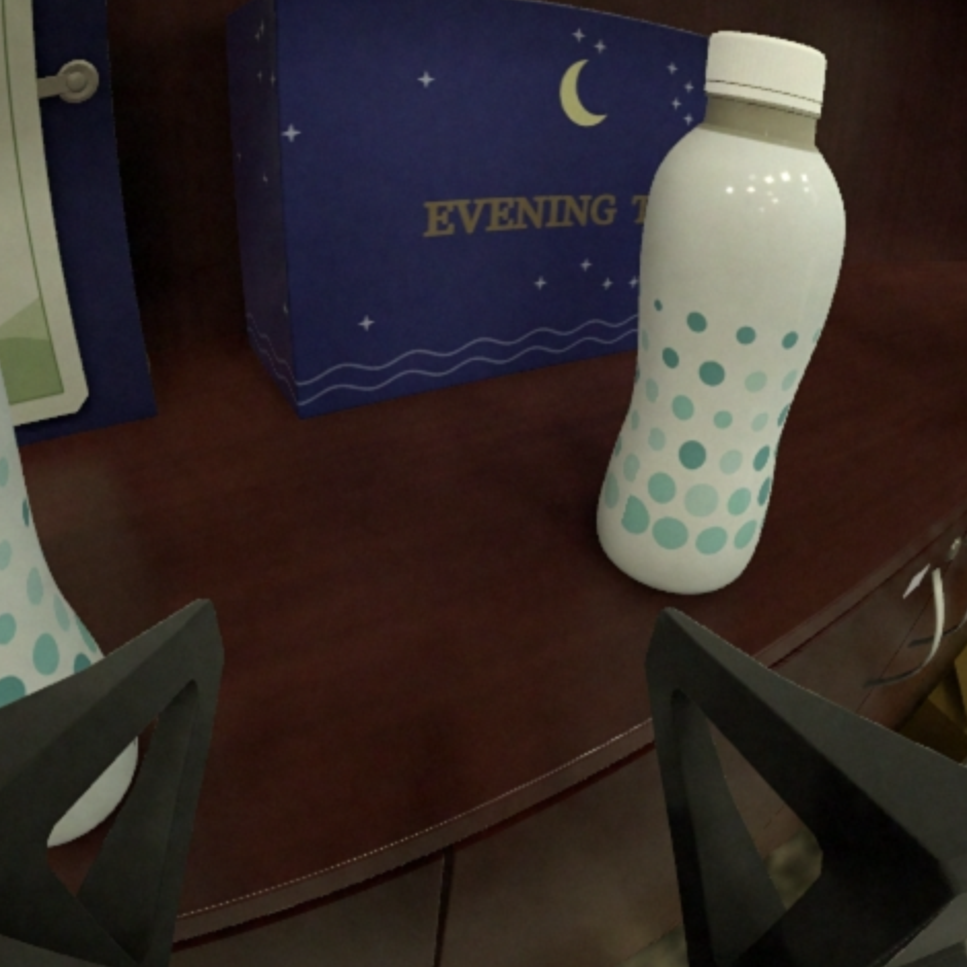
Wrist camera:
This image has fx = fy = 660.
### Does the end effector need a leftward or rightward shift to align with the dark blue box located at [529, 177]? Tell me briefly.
Right, I think.

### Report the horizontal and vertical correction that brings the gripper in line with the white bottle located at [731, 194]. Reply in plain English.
Needs 0.086 meters right and 0.072 meters up to point at the white bottle located at [731, 194].

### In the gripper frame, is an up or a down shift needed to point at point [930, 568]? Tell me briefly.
Shift down.

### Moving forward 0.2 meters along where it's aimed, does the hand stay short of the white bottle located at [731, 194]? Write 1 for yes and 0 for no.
0

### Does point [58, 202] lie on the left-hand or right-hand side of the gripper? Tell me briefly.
Confirmed: left.

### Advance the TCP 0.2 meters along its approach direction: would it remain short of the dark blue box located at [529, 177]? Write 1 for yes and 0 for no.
1

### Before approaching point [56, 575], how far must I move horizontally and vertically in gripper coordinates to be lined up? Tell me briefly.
Go 0.162 meters left and 0.079 meters down.

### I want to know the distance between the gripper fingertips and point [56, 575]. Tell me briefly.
The gap is 0.211 meters.

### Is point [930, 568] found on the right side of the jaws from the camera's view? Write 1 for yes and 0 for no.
1

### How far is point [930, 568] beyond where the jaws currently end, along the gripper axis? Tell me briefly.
Approximately 0.177 meters.

